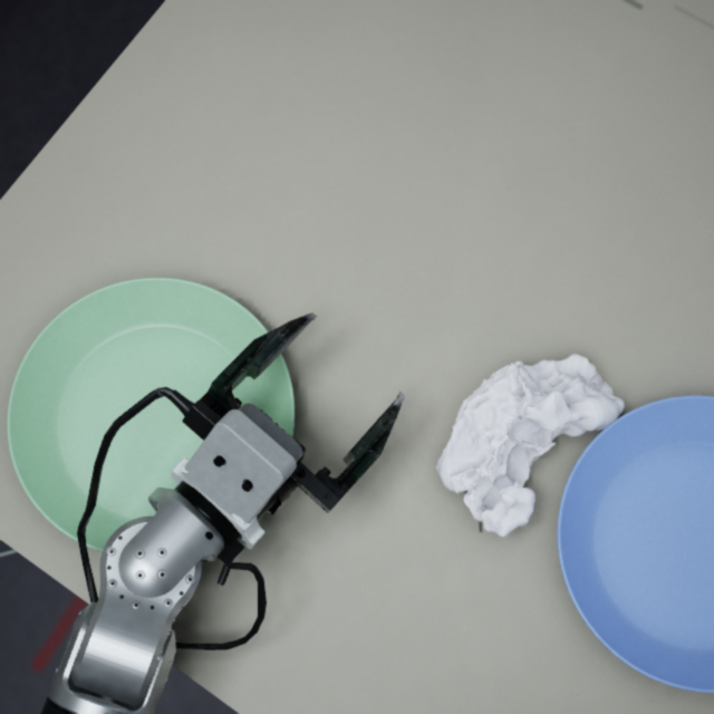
> The spot at (470,488) and the spot at (250,445): which is further from the camera? Use a full sentence.
Given the spot at (470,488) and the spot at (250,445), the farther one from the lens is the spot at (470,488).
> How much distance lies between the crumpled white tissue at (577,404) and the spot at (657,324), point to point in centimeters? Use a full sentence.
Between the crumpled white tissue at (577,404) and the spot at (657,324), the distance is 9.8 centimetres.
> What distance is there between the spot at (368,481) and the spot at (359,402) in centimeters? Use a full sentence.
The Euclidean distance from the spot at (368,481) to the spot at (359,402) measures 5.4 centimetres.
> Along the viewing direction, how far away is the crumpled white tissue at (577,404) in centimeters? Use a full sentence.
In this image, the depth of the crumpled white tissue at (577,404) is roughly 83.0 centimetres.
> i need the depth for the spot at (657,324)
I need it in centimeters. Use a full sentence.
From the lens, the spot at (657,324) is about 88.2 centimetres away.
> Distance from the spot at (209,59) to the spot at (522,196) in centimeters? Use a full sentence.
Taking depth into account, the spot at (522,196) and the spot at (209,59) are 24.9 centimetres apart.
> What depth would a depth sensor at the camera report for the spot at (359,402) in centimeters? Use a full sentence.
The spot at (359,402) has a depth from the camera of 87.0 centimetres.
> How far does the spot at (522,196) lie from the point of view of this shot in centimeters? Use a full sentence.
The depth of the spot at (522,196) is 90.8 centimetres.
